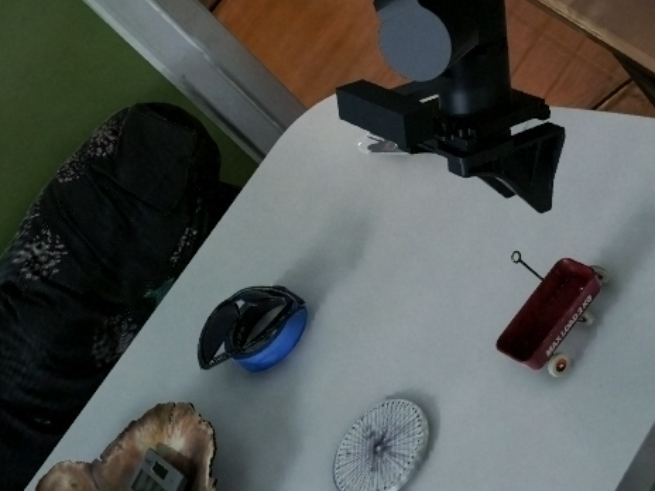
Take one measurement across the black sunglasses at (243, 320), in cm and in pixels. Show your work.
True size ~ 5.8 cm
Edges: (227, 298), (258, 342)
Apparent size = sqrt((258 - 227)**2 + (342 - 298)**2) = 54 px
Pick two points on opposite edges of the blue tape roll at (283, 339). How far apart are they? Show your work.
True size ~ 8.0 cm
Edges: (244, 368), (306, 323)
Apparent size = sqrt((306 - 244)**2 + (368 - 323)**2) = 77 px
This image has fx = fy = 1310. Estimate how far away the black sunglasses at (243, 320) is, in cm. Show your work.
Distance = focal length * true size / apparent size = 1310 * 5.8 / 54 = 140.7 cm
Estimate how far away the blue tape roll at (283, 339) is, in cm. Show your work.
Distance = focal length * true size / apparent size = 1310 * 8.0 / 77 = 136.1 cm
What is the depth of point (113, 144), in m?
1.950
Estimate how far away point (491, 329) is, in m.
1.184
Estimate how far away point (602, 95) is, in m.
2.547
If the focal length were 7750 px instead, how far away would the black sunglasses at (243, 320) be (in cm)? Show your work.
Distance = focal length * true size / apparent size = 7750 * 5.8 / 54 = 832.4 cm
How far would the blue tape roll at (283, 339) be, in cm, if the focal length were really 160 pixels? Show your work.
Distance = focal length * true size / apparent size = 160 * 8.0 / 77 = 16.6 cm
